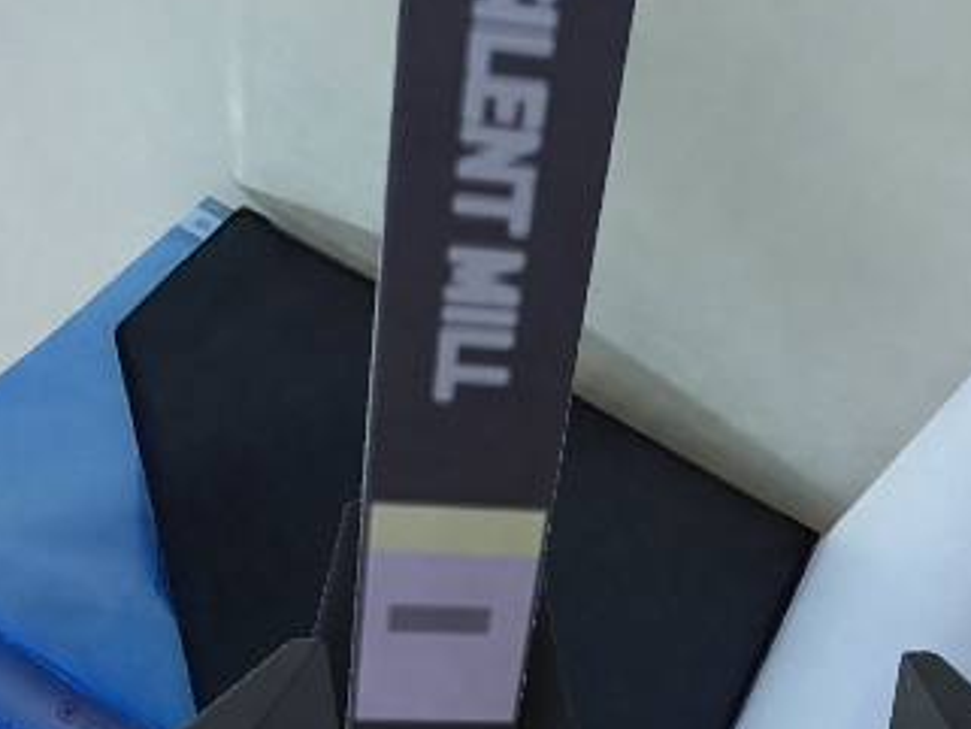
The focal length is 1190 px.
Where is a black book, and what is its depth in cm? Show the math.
Location: (461, 334)
Endpoints: (375, 302), (583, 317)
Size in the image = sqrt((583 - 375)**2 + (317 - 302)**2) = 209 px
Physical size ~ 2.7 cm
Distance from the camera = focal length * physical size / size in the image = 1190 * 2.7 / 209 = 15.4 cm
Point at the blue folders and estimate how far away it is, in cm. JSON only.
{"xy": [55, 561], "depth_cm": 47.4}
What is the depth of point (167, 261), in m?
0.564
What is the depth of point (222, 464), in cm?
51.2
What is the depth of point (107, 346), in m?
0.531
